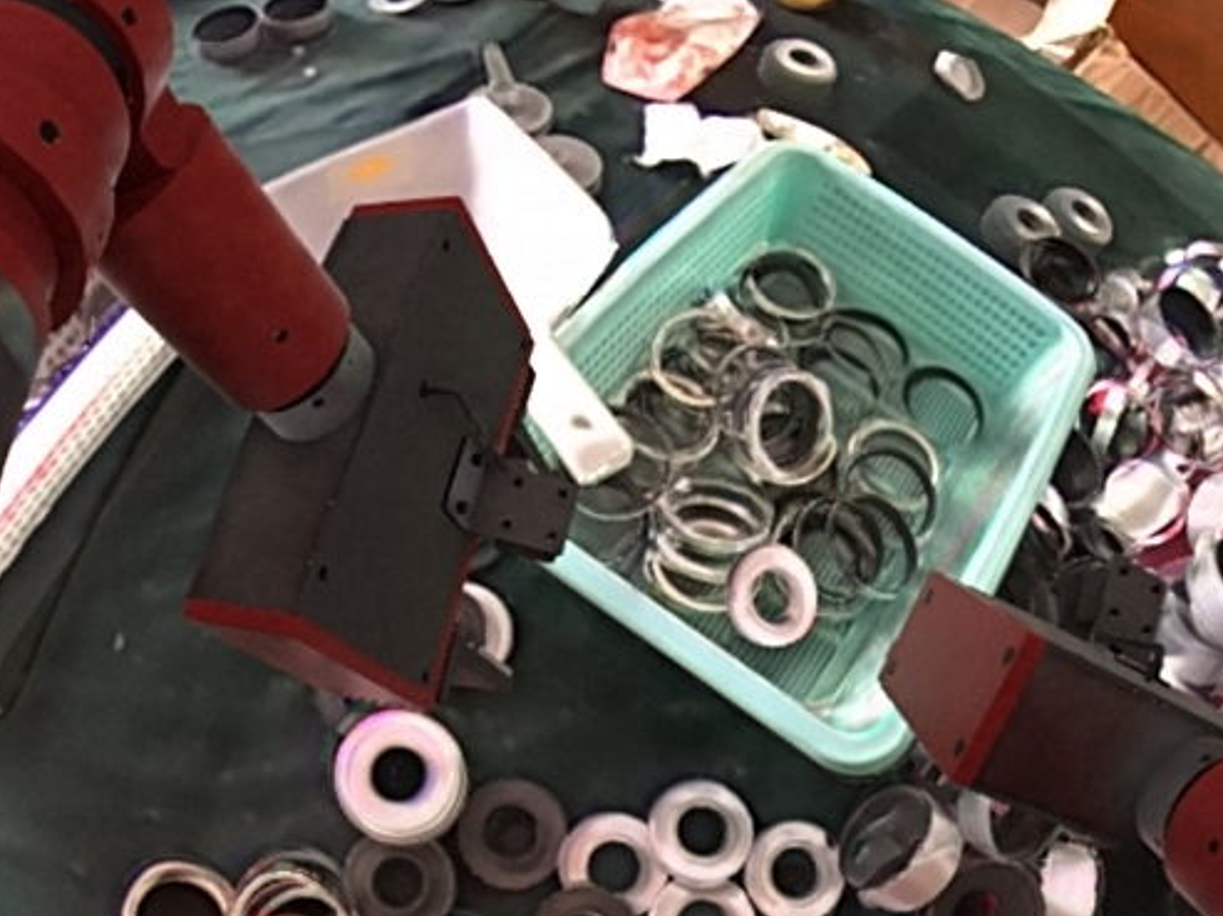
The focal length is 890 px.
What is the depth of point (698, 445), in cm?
54.3
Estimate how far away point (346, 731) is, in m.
0.449
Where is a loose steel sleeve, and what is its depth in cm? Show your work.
Pixel: (901, 817)
Endpoints: (867, 893), (935, 802)
Apparent size = √((935 - 867)² + (893 - 802)²) = 114 px
Actual size ≈ 6.0 cm
Distance = focal length · actual size / apparent size = 890 · 6.0 / 114 = 46.8 cm
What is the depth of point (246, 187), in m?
0.168
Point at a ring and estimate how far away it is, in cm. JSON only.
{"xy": [685, 472], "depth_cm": 54.6}
